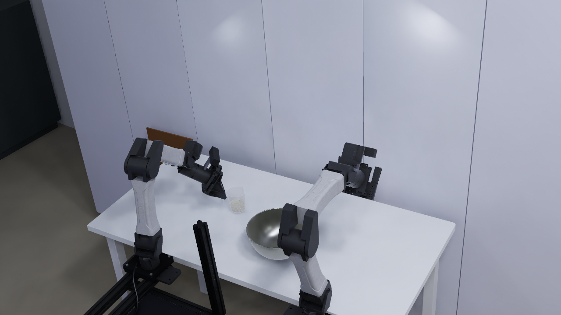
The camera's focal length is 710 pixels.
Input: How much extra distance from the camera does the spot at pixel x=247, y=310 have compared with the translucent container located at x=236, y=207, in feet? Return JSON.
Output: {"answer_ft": 2.1}
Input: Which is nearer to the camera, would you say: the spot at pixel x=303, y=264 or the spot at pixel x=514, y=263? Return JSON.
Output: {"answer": "spot at pixel x=303, y=264"}
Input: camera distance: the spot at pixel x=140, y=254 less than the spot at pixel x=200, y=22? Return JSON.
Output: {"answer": true}
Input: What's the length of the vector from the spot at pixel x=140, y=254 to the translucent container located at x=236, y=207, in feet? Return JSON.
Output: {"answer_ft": 1.4}
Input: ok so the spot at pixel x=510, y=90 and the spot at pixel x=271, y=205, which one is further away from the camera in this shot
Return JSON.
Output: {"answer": "spot at pixel x=271, y=205"}
